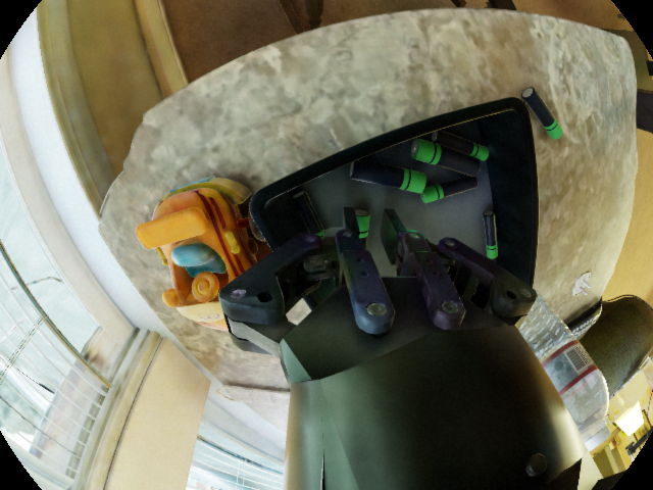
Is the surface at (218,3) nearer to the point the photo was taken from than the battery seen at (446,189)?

no

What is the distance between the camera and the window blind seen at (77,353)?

17.7 cm

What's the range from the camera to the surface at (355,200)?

17.7 cm

